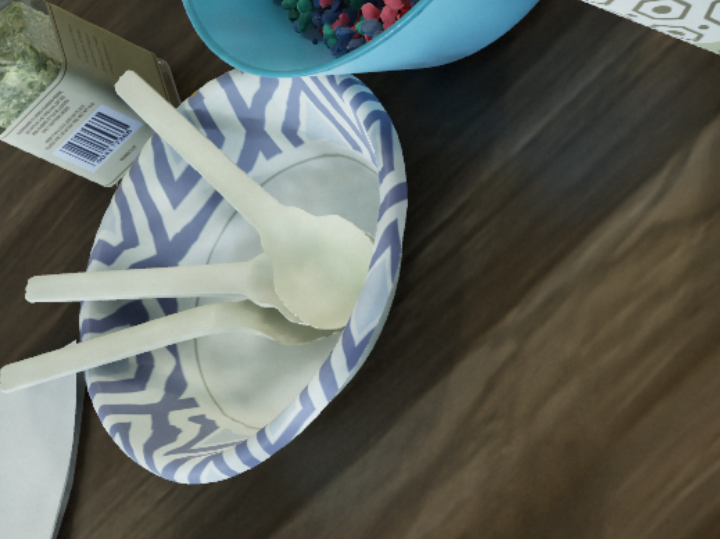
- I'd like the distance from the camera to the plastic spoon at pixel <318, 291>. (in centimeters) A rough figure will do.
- About 120 cm
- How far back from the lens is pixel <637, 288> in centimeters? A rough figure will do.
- About 112 cm
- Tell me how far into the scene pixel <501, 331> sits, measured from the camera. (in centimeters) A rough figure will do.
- About 116 cm
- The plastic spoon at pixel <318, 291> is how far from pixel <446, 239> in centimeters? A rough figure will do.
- About 5 cm
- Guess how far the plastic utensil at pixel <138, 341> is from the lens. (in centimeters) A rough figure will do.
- About 123 cm
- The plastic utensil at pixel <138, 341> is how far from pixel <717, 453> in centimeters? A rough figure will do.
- About 25 cm
